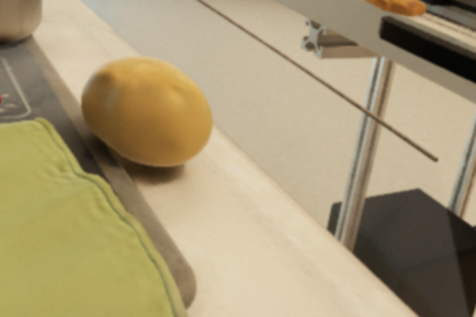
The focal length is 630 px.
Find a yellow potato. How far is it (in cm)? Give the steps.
Location: (164, 110)
Edges: (95, 69), (201, 151)
Size in the image = sqrt((201 - 95)^2 + (151 - 69)^2) = 134 px
Real size: about 4.4 cm
Depth = focal length * real size / size in the image = 630 * 4.4 / 134 = 20.7 cm
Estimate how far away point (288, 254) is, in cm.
17.4
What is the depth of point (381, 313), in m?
0.156
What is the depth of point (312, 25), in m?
0.335
